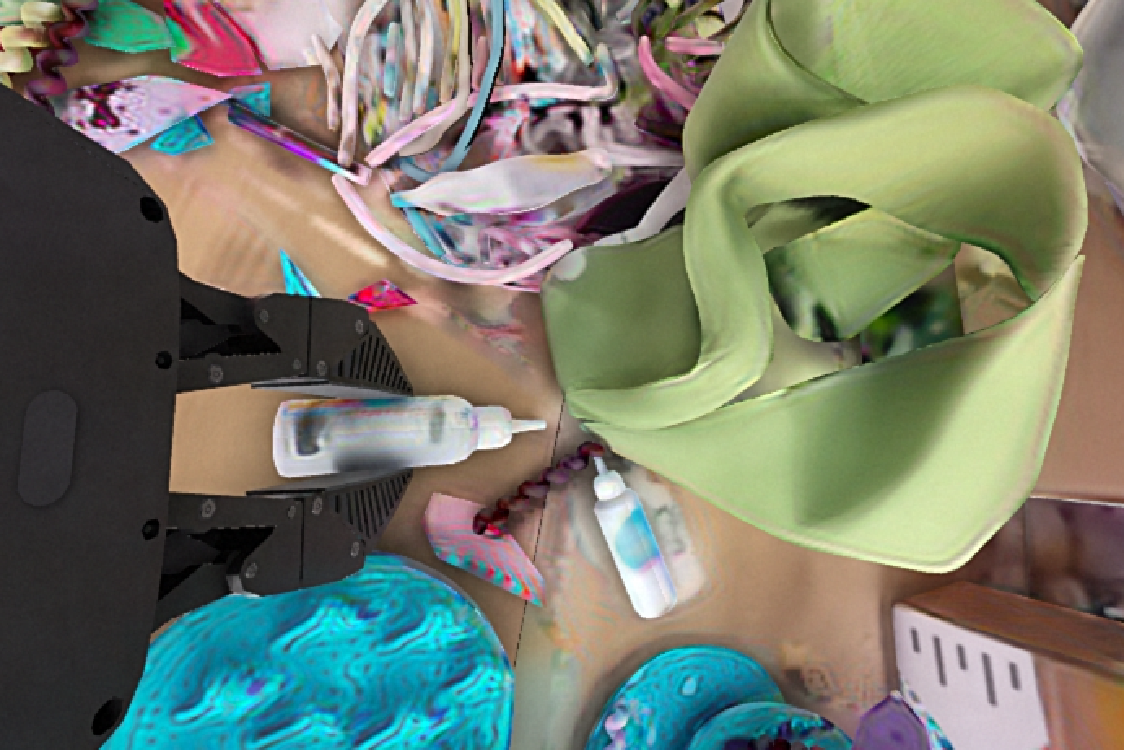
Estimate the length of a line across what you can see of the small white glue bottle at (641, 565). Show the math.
Actual span: about 6.3 cm
Endpoints: (613, 497), (661, 614)
Apparent span = sqrt((661 - 613)^2 + (614 - 497)^2) = 126 px
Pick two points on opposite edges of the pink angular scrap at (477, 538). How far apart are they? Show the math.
Actual span: about 6.2 cm
Endpoints: (424, 513), (534, 566)
Apparent span = sqrt((534 - 424)^2 + (566 - 513)^2) = 122 px
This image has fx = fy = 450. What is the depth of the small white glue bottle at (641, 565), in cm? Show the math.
Depth = focal length * actual span / apparent span = 450 * 6.3 / 126 = 22.5 cm
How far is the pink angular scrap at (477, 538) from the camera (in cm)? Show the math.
Depth = focal length * actual span / apparent span = 450 * 6.2 / 122 = 22.9 cm
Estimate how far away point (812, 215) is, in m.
0.184
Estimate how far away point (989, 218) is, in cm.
12.8
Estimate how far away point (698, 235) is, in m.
0.133
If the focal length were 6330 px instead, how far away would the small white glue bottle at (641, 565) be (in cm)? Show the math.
Depth = focal length * actual span / apparent span = 6330 * 6.3 / 126 = 316.5 cm
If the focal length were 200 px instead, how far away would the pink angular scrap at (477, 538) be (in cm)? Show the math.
Depth = focal length * actual span / apparent span = 200 * 6.2 / 122 = 10.2 cm
